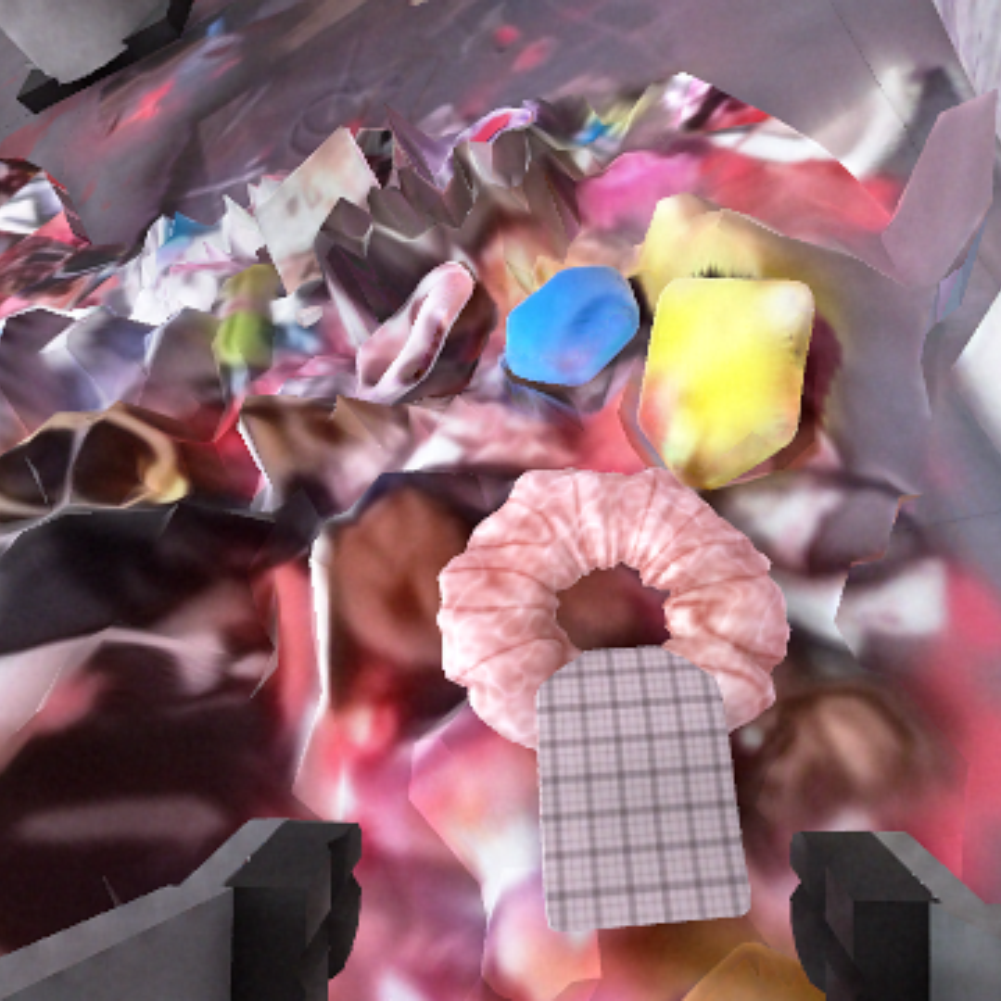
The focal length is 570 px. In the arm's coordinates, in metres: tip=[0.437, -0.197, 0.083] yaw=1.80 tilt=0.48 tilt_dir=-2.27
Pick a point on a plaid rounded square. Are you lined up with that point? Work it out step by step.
Plaid rounded square: at (646, 813)
Going straight down, the gripper lands at: (633, 833)
Gap right in the image ≈ 0.003 m
Gap up in the image ≈ 0.004 m
Image right, in the arm's axes = (cos(yaw), sin(yaw)) = (cos(1.80), sin(1.80)) = (-0.227, 0.974)
Image up, in the arm's axes = (-sin(yaw), cos(yaw)) = (-0.974, -0.227)
Move = gap right × image right + gap up × image up = 0.003 × (-0.227, 0.974) + 0.004 × (-0.974, -0.227) = (-0.005, 0.002) m
New position = tip + move = (0.437, -0.197) + (-0.005, 0.002) = (0.432, -0.195) m
Length of the move = √((-0.005)² + 0.002²) = 0.005 m
Lined up (within 0.02 m)? 0.005 < 0.02, so yes
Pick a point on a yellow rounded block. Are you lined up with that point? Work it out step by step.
Yellow rounded block: at (735, 421)
Going straight down, the gripper lands at: (633, 833)
Gap right in the image ≈ 0.031 m
Gap up in the image ≈ 0.103 m
Image right, in the arm's axes = (cos(yaw), sin(yaw)) = (cos(1.80), sin(1.80)) = (-0.227, 0.974)
Image up, in the arm's axes = (-sin(yaw), cos(yaw)) = (-0.974, -0.227)
Move = gap right × image right + gap up × image up = 0.031 × (-0.227, 0.974) + 0.103 × (-0.974, -0.227) = (-0.107, 0.007) m
New position = tip + move = (0.437, -0.197) + (-0.107, 0.007) = (0.330, -0.190) m
Length of the move = √((-0.107)² + 0.007²) = 0.107 m
Lined up (within 0.02 m)? 0.107 ≥ 0.02, so no
